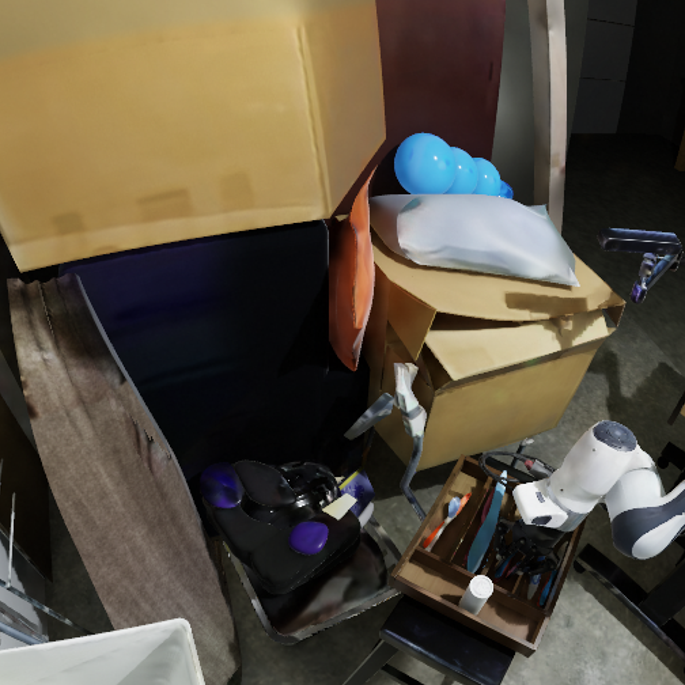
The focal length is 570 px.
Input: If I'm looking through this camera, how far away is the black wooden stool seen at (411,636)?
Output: 86.2 centimetres
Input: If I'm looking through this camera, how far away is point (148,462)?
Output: 117.0 centimetres
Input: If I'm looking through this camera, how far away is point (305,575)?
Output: 126.5 centimetres
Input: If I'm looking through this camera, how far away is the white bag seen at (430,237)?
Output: 123.7 centimetres
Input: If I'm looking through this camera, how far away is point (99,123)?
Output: 83.2 centimetres
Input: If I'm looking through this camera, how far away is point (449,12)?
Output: 118.9 centimetres
